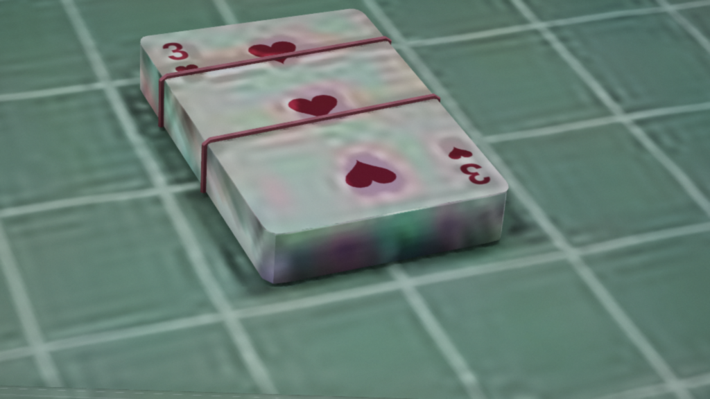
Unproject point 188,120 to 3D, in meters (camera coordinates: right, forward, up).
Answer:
(-0.037, 0.422, 0.018)

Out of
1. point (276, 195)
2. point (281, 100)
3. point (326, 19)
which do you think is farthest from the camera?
point (326, 19)

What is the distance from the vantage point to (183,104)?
0.425 metres

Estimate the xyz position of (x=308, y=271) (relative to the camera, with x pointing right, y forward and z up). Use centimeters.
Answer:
(-1.0, 39.4, -1.5)

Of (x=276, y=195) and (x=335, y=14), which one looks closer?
(x=276, y=195)

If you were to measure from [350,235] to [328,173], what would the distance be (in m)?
0.018

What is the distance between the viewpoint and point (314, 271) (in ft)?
1.294

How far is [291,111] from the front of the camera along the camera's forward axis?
42.6 centimetres

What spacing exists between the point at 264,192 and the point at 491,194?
4.9 centimetres

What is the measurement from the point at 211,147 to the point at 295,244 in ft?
0.117

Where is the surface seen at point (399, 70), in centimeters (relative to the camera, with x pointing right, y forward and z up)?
(1.0, 44.4, 3.1)

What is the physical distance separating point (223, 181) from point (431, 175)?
1.77 inches

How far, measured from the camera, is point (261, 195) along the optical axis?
396 millimetres

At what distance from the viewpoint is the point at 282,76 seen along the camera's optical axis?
438 millimetres

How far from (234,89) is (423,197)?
2.31 inches

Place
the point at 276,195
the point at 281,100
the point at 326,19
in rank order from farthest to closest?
the point at 326,19, the point at 281,100, the point at 276,195

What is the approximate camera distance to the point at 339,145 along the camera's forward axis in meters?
0.415

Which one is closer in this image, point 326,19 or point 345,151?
point 345,151

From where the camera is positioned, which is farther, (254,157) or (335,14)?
(335,14)

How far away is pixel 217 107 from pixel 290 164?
0.092 feet

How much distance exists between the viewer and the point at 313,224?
38.9 centimetres

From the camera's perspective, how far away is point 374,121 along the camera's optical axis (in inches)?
16.70

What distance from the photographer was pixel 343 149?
1.357 feet
